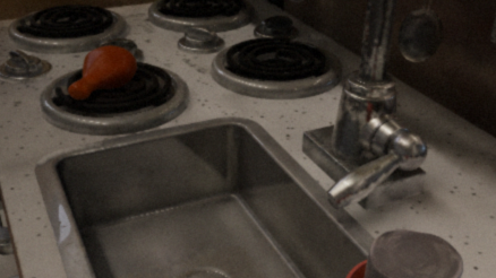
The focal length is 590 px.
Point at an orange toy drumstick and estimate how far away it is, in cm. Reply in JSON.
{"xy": [112, 61], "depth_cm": 51.5}
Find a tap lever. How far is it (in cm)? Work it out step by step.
Location: (401, 150)
Endpoints: (353, 204), (412, 132)
Apparent size = √((412 − 353)² + (204 − 132)²) = 93 px
True size ≈ 6.3 cm
Distance = focal length × true size / apparent size = 590 × 6.3 / 93 = 40.0 cm
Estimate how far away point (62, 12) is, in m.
0.696
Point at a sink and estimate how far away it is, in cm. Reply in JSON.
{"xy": [232, 227], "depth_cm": 50.2}
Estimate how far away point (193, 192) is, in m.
0.524
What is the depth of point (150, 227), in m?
0.500
